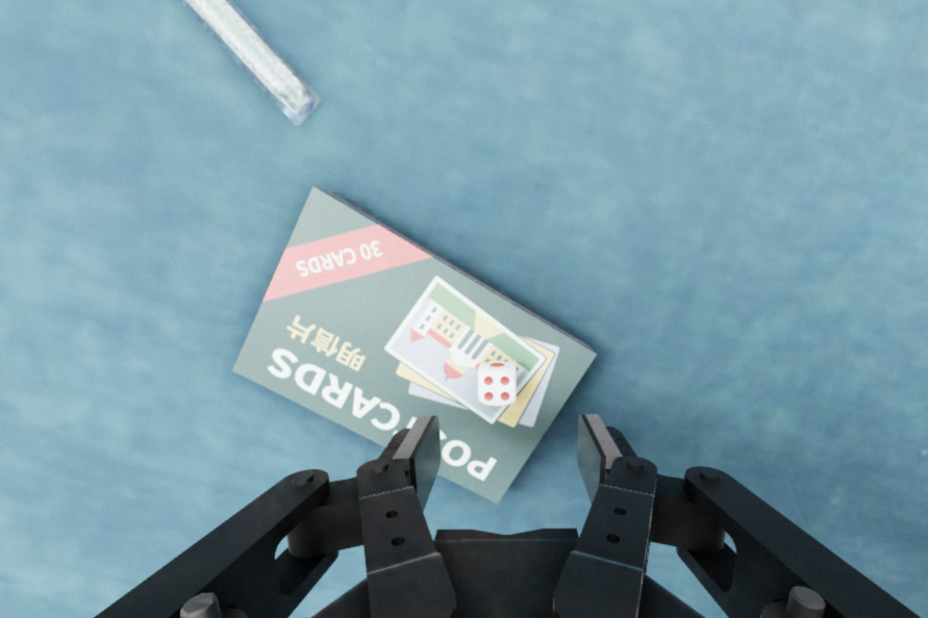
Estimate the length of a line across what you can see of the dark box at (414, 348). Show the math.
Actual size: about 14.4 cm
Opposite edges: (273, 277), (553, 418)
Size in pixels = sqrt((553 - 273)^2 + (418 - 277)^2) = 313 px
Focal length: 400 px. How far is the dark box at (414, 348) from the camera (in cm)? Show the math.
Depth = focal length * actual size / size in pixels = 400 * 14.4 / 313 = 18.4 cm
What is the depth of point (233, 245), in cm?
19.3
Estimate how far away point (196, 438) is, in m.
0.217
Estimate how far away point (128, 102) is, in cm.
17.7
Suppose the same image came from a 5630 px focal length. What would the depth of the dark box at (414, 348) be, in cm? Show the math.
Depth = focal length * actual size / size in pixels = 5630 * 14.4 / 313 = 259.0 cm
